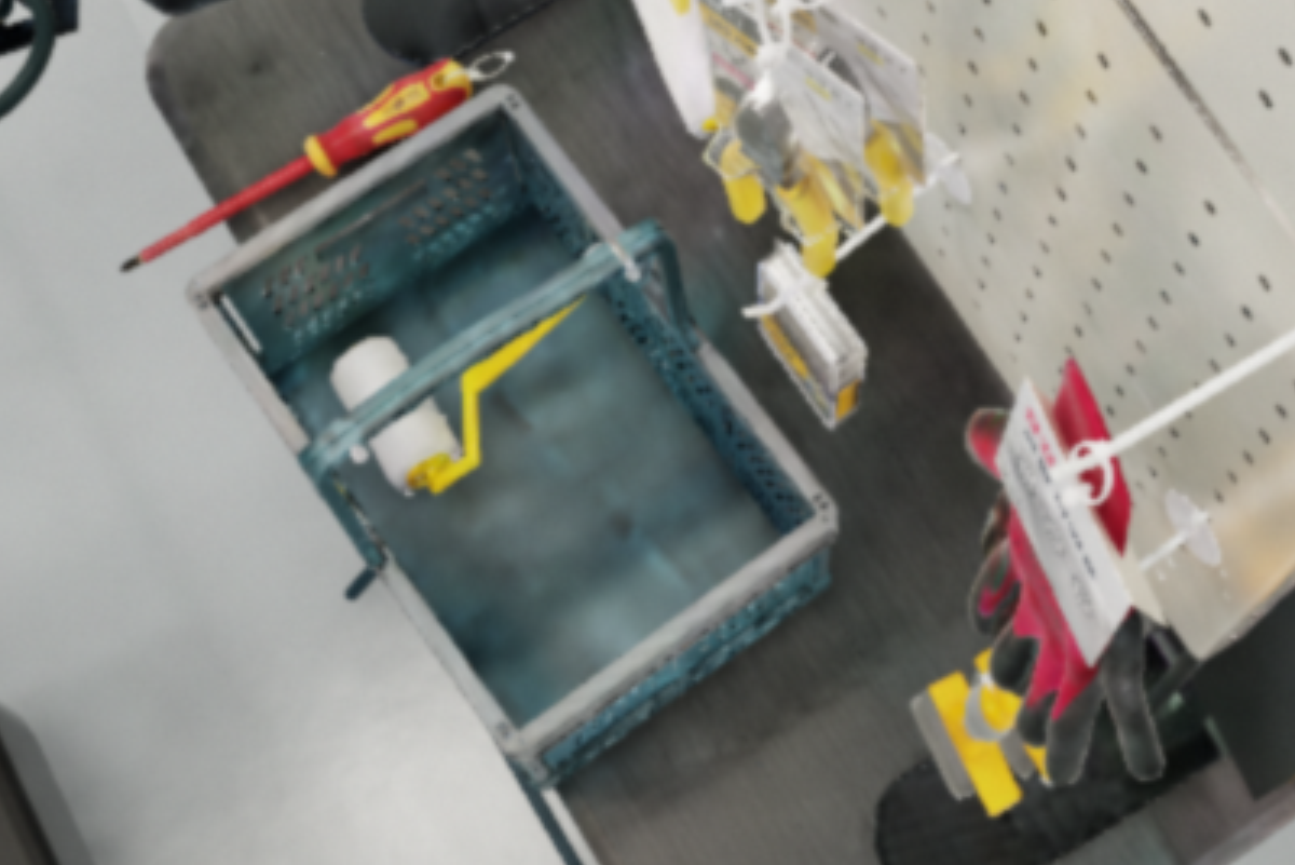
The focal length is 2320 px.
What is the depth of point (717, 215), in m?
1.369
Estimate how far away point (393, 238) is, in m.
1.274
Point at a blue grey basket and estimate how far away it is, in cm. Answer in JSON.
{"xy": [629, 510], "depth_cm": 130.3}
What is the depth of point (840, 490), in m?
1.318
